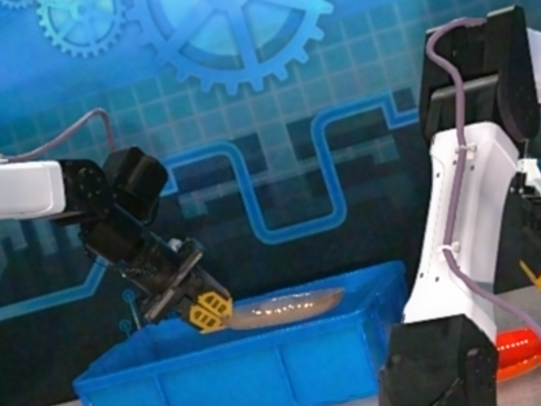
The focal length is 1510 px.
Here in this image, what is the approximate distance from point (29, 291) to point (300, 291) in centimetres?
44.7

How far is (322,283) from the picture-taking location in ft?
6.16

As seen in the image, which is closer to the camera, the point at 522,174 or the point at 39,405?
the point at 522,174

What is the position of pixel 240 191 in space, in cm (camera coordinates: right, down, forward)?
(-4.0, -1.6, 202.4)

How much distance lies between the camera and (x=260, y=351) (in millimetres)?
1681

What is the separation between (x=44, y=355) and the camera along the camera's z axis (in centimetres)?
214.2

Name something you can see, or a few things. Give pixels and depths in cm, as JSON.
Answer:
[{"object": "clear pinkish plate", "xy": [288, 310], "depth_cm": 167.8}]

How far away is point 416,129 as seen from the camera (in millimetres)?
1947

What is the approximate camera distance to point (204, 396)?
1.71 m

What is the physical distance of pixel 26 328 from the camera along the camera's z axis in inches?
84.34

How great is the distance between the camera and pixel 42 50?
81.14 inches

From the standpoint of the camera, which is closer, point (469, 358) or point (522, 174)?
point (469, 358)

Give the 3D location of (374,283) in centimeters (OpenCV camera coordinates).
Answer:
(12.8, 9.9, 185.8)

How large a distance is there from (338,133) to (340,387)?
0.43 m

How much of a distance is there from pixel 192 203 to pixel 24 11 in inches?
13.57

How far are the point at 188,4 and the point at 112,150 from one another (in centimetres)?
31.4

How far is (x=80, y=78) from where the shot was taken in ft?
6.74
